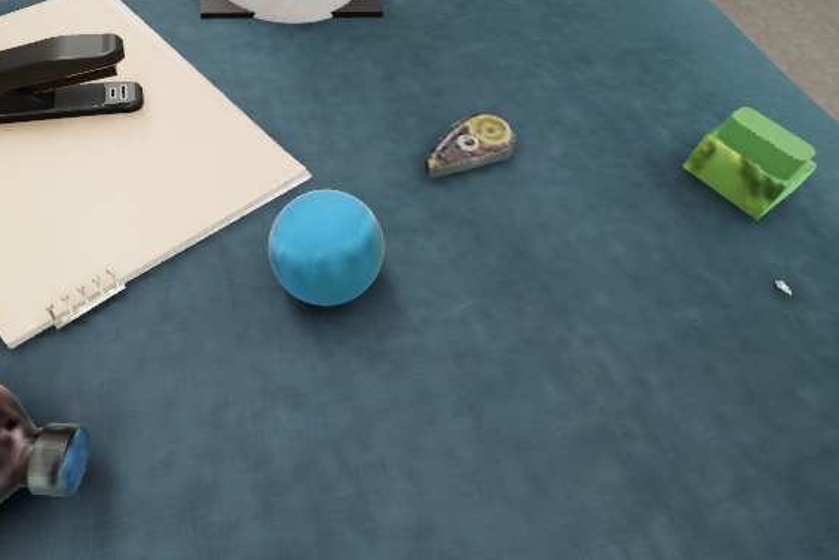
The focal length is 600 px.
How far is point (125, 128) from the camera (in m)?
0.44
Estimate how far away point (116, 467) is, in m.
0.30
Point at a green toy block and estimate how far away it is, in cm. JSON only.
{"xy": [728, 162], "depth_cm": 44.4}
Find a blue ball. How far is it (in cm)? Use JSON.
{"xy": [305, 247], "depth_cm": 32.0}
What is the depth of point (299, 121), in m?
0.47
